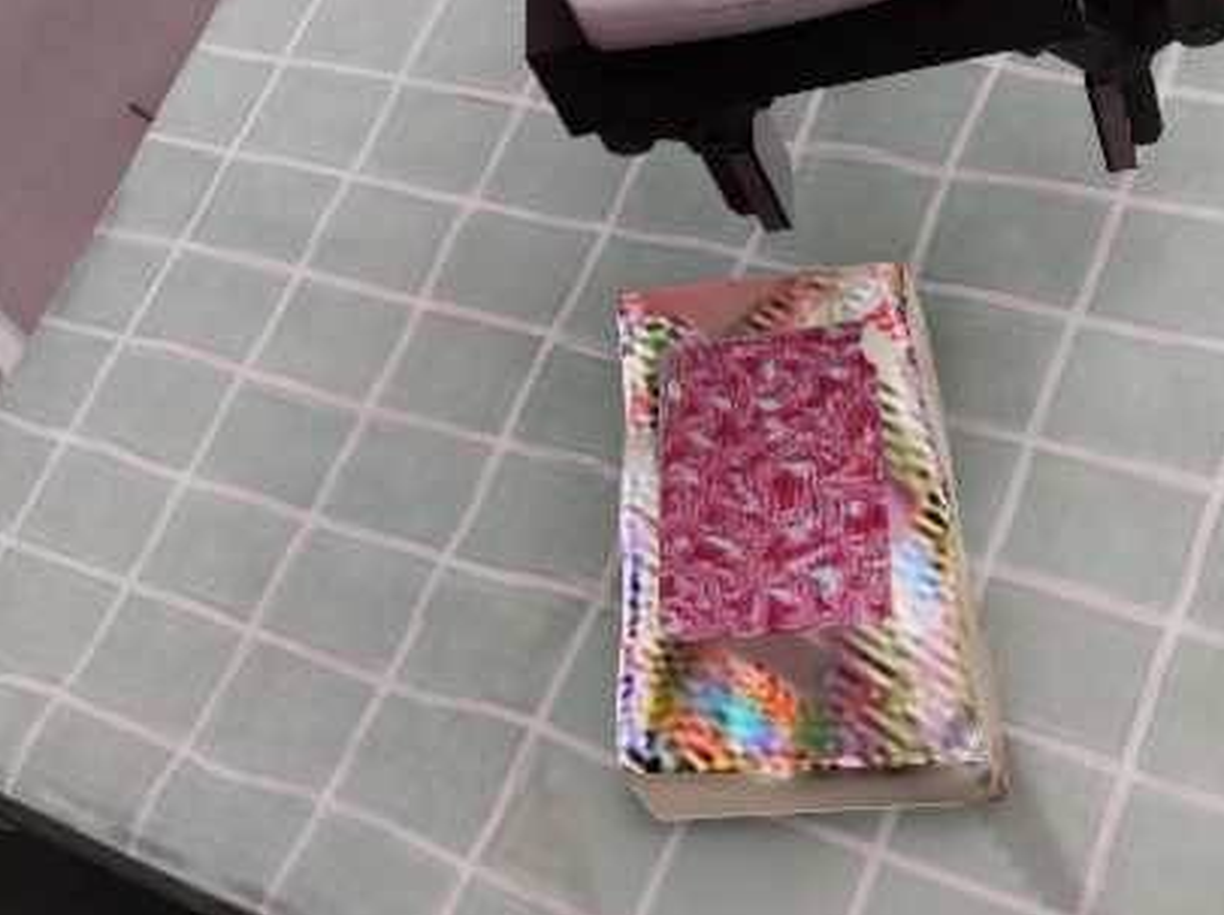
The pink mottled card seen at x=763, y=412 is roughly 6 cm across.
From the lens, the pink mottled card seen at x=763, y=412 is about 57 cm away.
